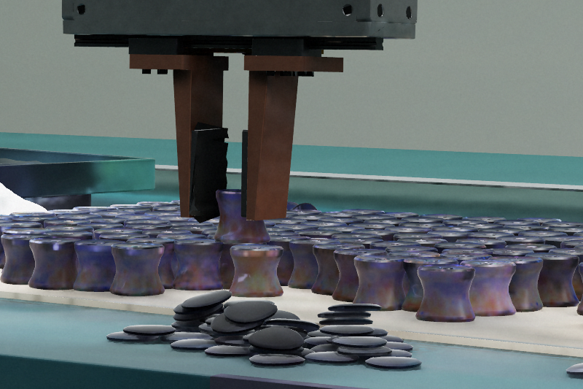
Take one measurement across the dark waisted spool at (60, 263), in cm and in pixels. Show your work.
Actual size: about 1.8 cm
Endpoints: (35, 263), (76, 264)
Apparent size = sqrt((76 - 35)^2 + (264 - 263)^2) = 41 px
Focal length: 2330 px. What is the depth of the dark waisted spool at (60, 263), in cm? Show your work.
Depth = focal length * actual size / apparent size = 2330 * 1.8 / 41 = 102.3 cm
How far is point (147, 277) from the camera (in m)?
1.003
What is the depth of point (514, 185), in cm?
178.8
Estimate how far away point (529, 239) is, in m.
1.068
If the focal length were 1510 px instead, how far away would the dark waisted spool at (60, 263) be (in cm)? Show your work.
Depth = focal length * actual size / apparent size = 1510 * 1.8 / 41 = 66.3 cm
